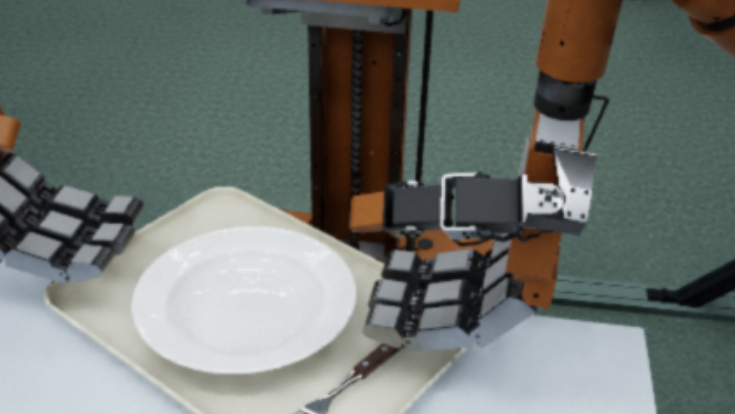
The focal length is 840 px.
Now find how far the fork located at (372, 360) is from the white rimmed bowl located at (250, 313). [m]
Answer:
The 3D distance between the white rimmed bowl located at (250, 313) and the fork located at (372, 360) comes to 0.134 meters.
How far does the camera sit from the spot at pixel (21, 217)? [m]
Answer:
Looking through the camera, the spot at pixel (21, 217) is about 0.828 meters away.
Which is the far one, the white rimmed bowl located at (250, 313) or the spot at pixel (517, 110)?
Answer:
Looking at the white rimmed bowl located at (250, 313) and the spot at pixel (517, 110), the one further back is the spot at pixel (517, 110).
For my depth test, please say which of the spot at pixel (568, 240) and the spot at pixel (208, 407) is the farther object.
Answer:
Of the pair the spot at pixel (568, 240) and the spot at pixel (208, 407), the one farther out is the spot at pixel (568, 240).
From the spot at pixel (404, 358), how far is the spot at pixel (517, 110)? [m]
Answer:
Between the spot at pixel (404, 358) and the spot at pixel (517, 110), the distance is 1.849 meters.
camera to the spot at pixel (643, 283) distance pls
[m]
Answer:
The estimated depth of the spot at pixel (643, 283) from the camera is 1.867 meters.
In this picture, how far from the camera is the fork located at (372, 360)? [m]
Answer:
In this image, the depth of the fork located at (372, 360) is roughly 0.772 meters.
